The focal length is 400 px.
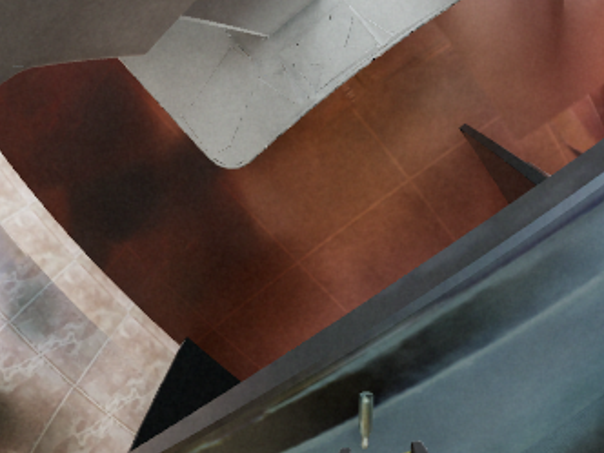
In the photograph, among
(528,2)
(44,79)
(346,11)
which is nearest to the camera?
(346,11)

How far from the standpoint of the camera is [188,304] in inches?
42.06

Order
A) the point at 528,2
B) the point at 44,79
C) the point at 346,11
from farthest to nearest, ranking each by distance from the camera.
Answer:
the point at 44,79, the point at 528,2, the point at 346,11

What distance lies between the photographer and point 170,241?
1.00m

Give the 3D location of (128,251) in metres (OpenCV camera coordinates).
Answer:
(-0.473, 0.059, 1.027)

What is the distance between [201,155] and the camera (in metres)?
0.90

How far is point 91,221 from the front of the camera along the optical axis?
1.00m

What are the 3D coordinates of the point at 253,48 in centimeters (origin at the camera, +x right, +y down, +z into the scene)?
(-7.7, -26.3, 55.7)

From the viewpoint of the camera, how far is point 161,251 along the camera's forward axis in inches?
39.87

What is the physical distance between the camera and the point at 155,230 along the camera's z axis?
0.99 m

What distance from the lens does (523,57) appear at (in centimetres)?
70.8

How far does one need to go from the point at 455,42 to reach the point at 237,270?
0.73 meters

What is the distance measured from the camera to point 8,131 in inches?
36.73

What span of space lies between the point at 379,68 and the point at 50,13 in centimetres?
73.8

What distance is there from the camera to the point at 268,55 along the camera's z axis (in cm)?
55.9

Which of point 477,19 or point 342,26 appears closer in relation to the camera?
point 342,26

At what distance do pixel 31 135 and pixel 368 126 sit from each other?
890 millimetres

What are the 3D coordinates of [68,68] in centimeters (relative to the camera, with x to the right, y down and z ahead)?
(-59.1, -40.1, 84.8)

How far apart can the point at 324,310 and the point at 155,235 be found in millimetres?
478

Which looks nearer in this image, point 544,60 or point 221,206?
point 544,60

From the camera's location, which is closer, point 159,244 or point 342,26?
point 342,26

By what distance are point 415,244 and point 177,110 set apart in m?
0.60

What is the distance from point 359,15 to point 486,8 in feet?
1.20
